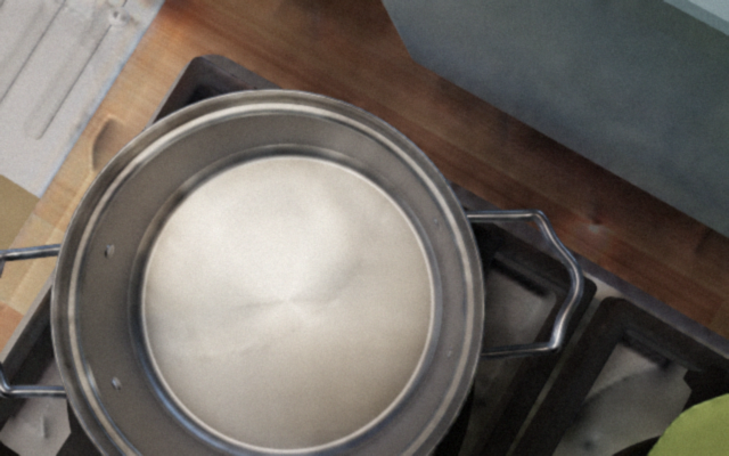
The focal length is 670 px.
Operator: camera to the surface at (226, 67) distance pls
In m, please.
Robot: 0.208 meters from the camera.
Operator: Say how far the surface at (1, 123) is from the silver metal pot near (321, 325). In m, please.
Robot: About 0.131 meters apart.
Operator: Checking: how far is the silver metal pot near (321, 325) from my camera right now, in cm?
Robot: I'd estimate 17.8 centimeters.
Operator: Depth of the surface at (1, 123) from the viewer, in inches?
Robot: Somewhere near 8.7 inches.
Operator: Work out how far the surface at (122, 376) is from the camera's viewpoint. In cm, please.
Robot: That's 16.7 centimeters.
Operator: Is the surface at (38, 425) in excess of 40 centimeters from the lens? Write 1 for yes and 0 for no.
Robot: 0
